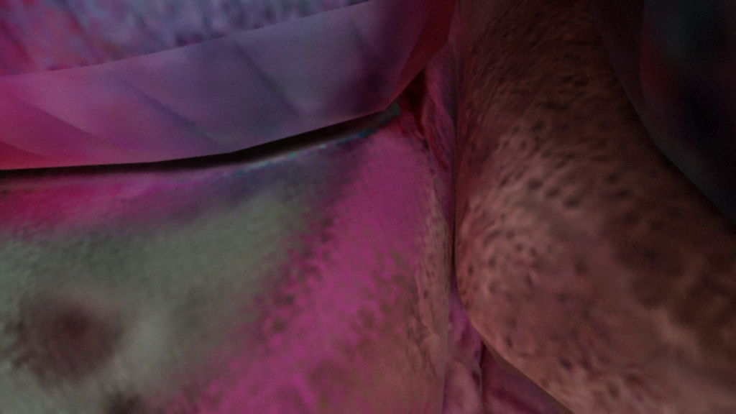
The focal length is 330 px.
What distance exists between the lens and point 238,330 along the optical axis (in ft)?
0.128

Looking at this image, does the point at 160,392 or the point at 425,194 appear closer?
the point at 160,392

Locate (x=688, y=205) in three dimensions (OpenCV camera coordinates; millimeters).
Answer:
(31, 0, 32)

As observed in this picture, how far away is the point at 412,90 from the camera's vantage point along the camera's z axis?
0.071 m

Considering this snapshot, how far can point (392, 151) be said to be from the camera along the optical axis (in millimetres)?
59

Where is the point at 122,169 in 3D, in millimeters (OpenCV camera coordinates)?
(-42, -6, 58)

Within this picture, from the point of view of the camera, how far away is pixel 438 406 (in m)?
0.050

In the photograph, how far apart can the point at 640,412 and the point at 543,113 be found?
3.6 centimetres

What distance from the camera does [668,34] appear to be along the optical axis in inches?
0.88

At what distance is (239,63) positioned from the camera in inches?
1.32

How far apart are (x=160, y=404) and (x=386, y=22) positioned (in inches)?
1.93

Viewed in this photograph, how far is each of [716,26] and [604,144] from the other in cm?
2.0

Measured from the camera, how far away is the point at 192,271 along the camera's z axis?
1.73 inches

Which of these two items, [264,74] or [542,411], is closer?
[264,74]

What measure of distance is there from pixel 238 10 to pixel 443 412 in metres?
0.079

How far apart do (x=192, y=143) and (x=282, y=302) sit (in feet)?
0.076

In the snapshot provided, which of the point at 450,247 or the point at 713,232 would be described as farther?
the point at 450,247

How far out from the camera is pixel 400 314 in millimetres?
45

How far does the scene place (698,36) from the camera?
20 millimetres

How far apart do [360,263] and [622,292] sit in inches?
1.14

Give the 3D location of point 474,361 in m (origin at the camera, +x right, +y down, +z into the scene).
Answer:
(0.026, 0.037, 0.081)
